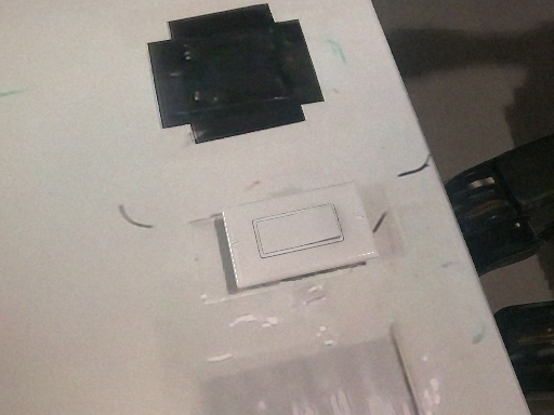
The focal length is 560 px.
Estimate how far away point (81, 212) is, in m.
0.47
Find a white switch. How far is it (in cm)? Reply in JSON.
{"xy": [255, 270], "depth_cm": 41.9}
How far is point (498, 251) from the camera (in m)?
0.69
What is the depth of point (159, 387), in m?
0.41
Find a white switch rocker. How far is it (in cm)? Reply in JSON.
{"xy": [304, 222], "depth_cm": 43.2}
